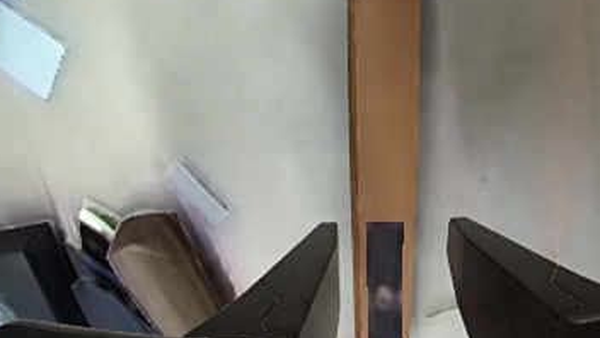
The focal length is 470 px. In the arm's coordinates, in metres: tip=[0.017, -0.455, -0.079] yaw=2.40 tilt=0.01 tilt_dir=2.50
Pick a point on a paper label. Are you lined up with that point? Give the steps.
Paper label: at (5, 31)
Where the gripper would land: (386, 208)
Error right in the image ≈ -0.121 m
Error up in the image ≈ 0.054 m
Image right, in the arm's axes = (cos(yaw), sin(yaw)) = (cos(2.40), sin(2.40)) = (-0.737, 0.675)
Image up, in the arm's axes = (-sin(yaw), cos(yaw)) = (-0.675, -0.737)
Move = error right × image right + error up × image up = -0.121 × (-0.737, 0.675) + 0.054 × (-0.675, -0.737) = (0.053, -0.121) m
Target = tip + move = (0.017, -0.455) + (0.053, -0.121) = (0.070, -0.576) m
Length of the move = √(0.053² + (-0.121)²) = 0.132 m
Lined up (within 0.02 m)? 0.132 ≥ 0.02, so no
